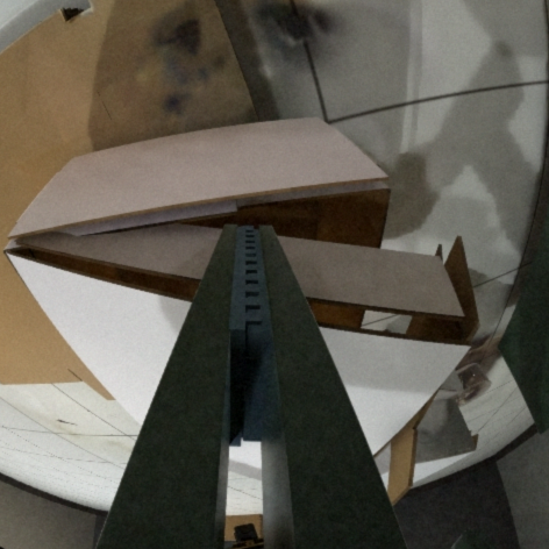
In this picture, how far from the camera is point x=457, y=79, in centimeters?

23.7 cm

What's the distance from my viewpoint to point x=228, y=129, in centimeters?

19.0 cm

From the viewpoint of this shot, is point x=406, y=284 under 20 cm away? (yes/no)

yes

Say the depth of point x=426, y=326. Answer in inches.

4.5 in

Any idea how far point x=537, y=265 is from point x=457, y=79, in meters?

0.271 m

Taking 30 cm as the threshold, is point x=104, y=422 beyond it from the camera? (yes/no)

yes

